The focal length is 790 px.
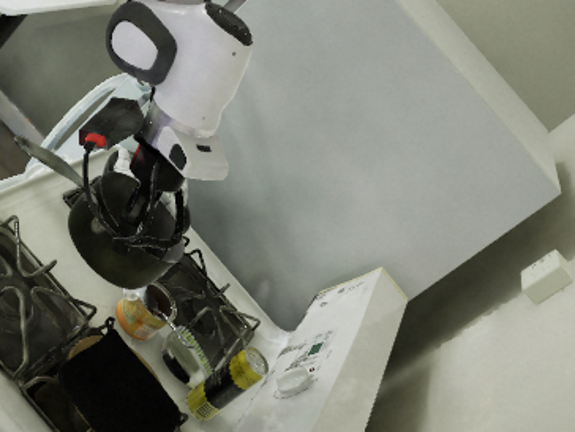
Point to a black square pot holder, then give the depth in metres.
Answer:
(128, 386), 1.145 metres

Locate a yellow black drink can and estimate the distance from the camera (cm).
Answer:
[214,386], 128.6 cm

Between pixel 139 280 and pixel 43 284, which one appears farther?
pixel 43 284

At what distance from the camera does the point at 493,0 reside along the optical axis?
2.553m

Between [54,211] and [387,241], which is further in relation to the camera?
[387,241]

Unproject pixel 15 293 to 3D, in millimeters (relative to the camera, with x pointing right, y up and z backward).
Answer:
(-407, -116, -1162)

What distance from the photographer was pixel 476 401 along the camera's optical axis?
1.315 metres

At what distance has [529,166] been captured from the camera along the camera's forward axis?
1509 mm

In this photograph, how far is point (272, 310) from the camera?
1727 mm

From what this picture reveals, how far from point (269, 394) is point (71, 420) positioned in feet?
0.969

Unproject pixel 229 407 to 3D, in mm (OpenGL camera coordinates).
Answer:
(-102, -337, -1398)

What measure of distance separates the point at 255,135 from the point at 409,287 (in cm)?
44.1

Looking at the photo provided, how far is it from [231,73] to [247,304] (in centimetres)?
82.6

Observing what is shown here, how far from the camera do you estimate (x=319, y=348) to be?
4.302 ft

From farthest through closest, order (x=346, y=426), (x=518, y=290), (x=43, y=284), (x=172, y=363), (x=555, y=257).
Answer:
(x=518, y=290), (x=555, y=257), (x=172, y=363), (x=43, y=284), (x=346, y=426)

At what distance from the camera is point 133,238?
0.896 metres

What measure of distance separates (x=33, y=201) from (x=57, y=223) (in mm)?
56

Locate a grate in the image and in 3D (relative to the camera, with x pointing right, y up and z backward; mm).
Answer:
(16, 223), at (-423, -12, -1214)

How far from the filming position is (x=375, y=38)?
1517 mm

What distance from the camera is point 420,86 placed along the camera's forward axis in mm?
1520
